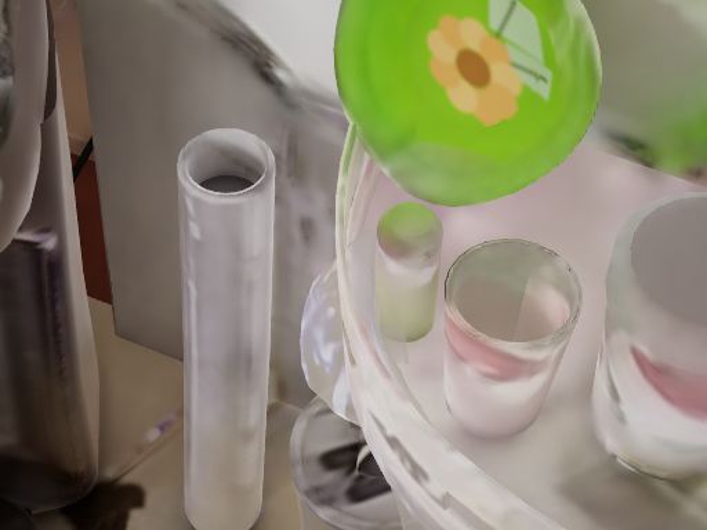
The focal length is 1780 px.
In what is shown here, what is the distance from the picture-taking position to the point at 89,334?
1.009m

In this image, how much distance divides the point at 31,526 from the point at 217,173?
0.257 metres

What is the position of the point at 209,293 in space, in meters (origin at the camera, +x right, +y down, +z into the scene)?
(-0.069, 0.014, 0.848)

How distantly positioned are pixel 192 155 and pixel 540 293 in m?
0.203

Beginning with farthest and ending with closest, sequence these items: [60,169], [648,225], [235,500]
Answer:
[235,500] > [60,169] > [648,225]

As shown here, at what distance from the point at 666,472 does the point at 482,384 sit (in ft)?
0.274

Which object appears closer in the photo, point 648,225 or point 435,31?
point 648,225

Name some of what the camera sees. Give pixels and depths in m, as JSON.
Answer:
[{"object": "clear pink cup", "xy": [490, 367], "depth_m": 0.661}, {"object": "pale green jar", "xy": [396, 260], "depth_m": 0.694}, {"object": "grey long tube", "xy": [229, 427], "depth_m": 0.933}]

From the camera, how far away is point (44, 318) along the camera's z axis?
2.883ft

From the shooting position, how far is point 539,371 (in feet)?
2.187

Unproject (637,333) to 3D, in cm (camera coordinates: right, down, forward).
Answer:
(10.1, 2.4, 63.2)

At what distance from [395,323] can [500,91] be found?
103 millimetres

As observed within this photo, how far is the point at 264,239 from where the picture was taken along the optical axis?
829mm

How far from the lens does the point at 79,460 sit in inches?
39.09

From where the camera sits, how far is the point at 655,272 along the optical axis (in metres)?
0.631

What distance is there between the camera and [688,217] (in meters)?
0.648

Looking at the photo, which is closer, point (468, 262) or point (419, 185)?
point (468, 262)

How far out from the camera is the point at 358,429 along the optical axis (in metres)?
0.911
